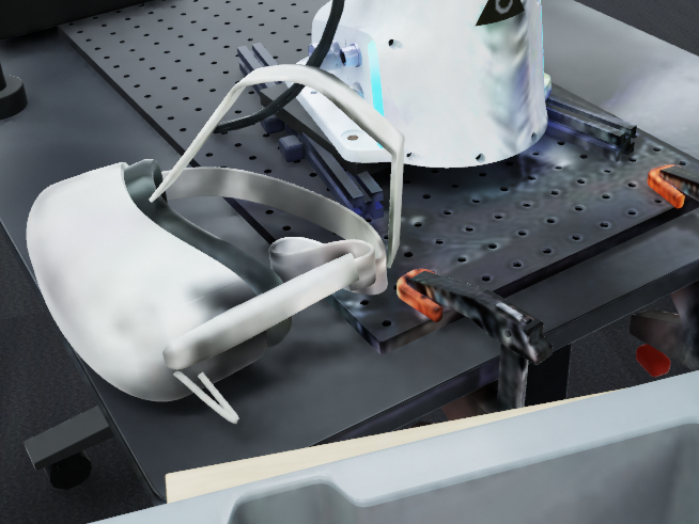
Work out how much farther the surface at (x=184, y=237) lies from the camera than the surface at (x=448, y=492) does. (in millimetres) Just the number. 295
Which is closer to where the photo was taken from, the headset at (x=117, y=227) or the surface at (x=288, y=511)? surface at (x=288, y=511)
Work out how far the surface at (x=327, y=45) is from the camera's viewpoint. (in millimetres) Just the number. 682
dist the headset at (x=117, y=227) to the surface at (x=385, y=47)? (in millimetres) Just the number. 220
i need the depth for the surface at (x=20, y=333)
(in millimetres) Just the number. 1987
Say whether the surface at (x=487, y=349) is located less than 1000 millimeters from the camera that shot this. Yes
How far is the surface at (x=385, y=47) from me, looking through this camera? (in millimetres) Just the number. 652
